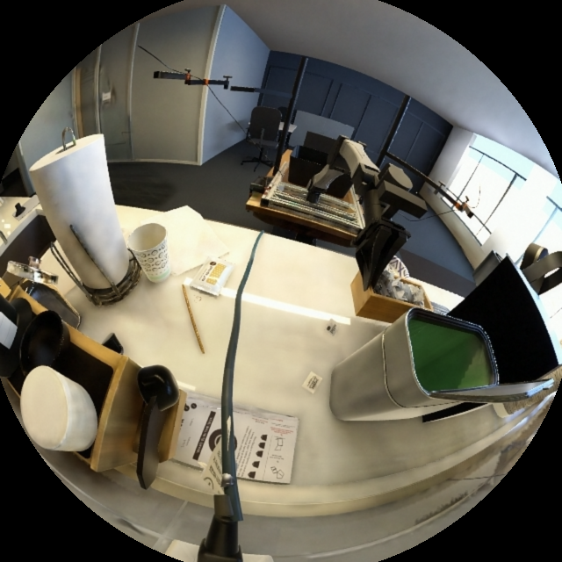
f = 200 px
Operator: the white round container at (82, 396) further than 4.2cm from cam
Write 1 for yes and 0 for no.
Robot: 1
Operator: Depth estimate for the paper towel roll at (81, 198), please.
Robot: 18.4cm
Operator: Say the depth of the wooden organizer at (121, 398).
Robot: 11.8cm
Operator: The power cable at (232, 350) or the steel recycle bin at (397, 360): which one is nearer the camera?
Robot: the power cable
Operator: Less than 20cm between the lens and the surface at (458, 428)? Write 1 for yes and 0 for no.
Robot: 0
Operator: What's the range from the camera to the black coffee machine at (507, 293)?
Robot: 20.5cm
Operator: Which is farther out, the surface at (393, 384) or the surface at (401, 286)?
Robot: the surface at (401, 286)
Operator: What's the as-the-crow-flies distance from the steel recycle bin at (397, 360) to the power cable at (232, 350)?
Robot: 18.0cm
